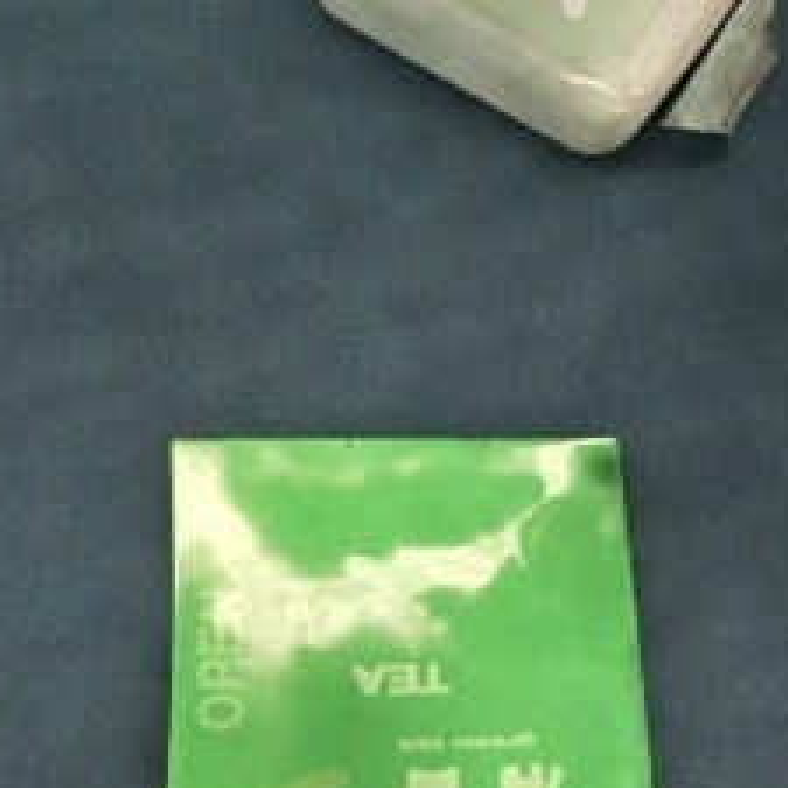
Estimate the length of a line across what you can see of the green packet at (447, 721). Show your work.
True size ≈ 8.4 cm
Endpoints: (172, 721), (647, 721)
Size in pixels = 647 - 172 = 475 px
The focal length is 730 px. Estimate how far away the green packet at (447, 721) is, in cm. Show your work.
Distance from the camera = focal length × true size / size in pixels = 730 × 8.4 / 475 = 12.9 cm
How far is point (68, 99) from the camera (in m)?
0.154
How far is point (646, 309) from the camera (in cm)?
14.8
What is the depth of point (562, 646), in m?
0.131
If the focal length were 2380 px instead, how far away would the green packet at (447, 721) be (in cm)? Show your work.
Distance from the camera = focal length × true size / size in pixels = 2380 × 8.4 / 475 = 42.1 cm
